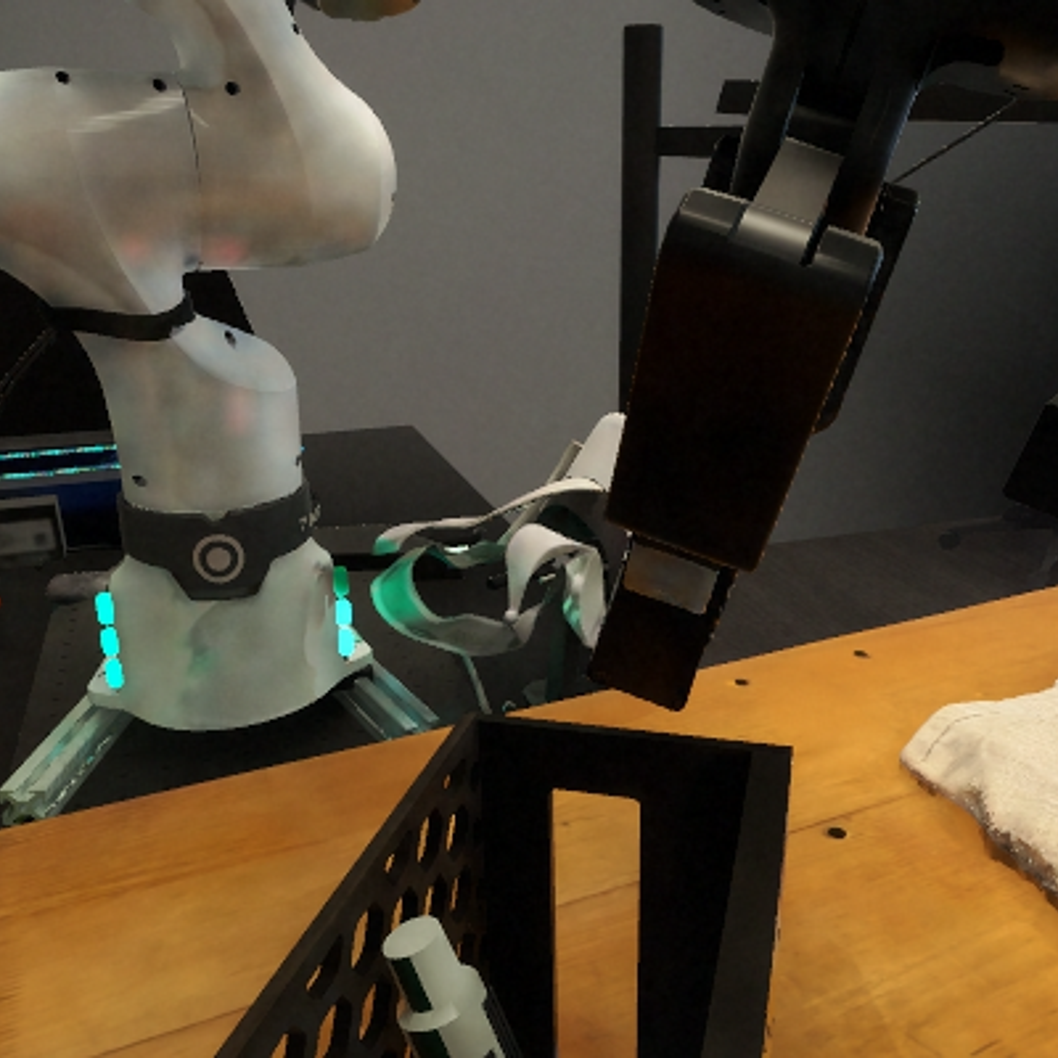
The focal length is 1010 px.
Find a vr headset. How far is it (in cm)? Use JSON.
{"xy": [569, 503], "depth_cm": 71.6}
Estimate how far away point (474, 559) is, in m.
0.750
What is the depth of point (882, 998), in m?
0.336
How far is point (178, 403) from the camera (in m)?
0.586
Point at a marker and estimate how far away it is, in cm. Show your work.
Position in the image: (443, 990)
Edge pixels: (397, 1019), (482, 981)
Size in pixels = √((482 − 397)² + (1019 − 981)²) = 93 px
True size ≈ 1.7 cm
Depth = focal length × true size ÷ size in pixels = 1010 × 1.7 ÷ 93 = 18.5 cm
